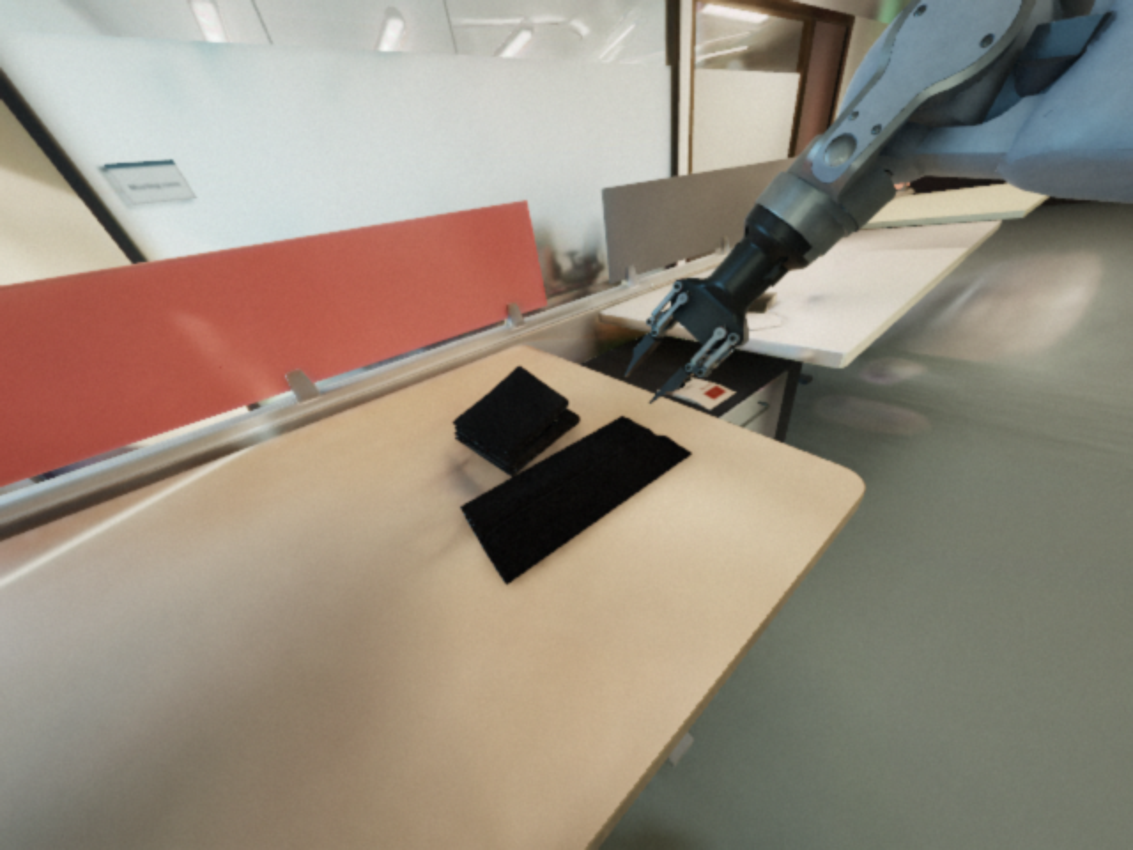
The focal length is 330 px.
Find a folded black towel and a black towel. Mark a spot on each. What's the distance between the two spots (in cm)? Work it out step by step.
Folded black towel: pixel (503, 431), depth ≈ 54.8 cm
Black towel: pixel (602, 466), depth ≈ 47.7 cm
Offset in the image plane ≈ 16.5 cm
Depth offset = 54.8 - 47.7 = 7.1 cm
Distance = sqrt(offset in the image plane^2 + depth offset^2) = sqrt(16.5^2 + 7.1^2) = 18.0 cm
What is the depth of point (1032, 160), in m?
0.176
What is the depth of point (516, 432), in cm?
53.4
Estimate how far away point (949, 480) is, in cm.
122.8
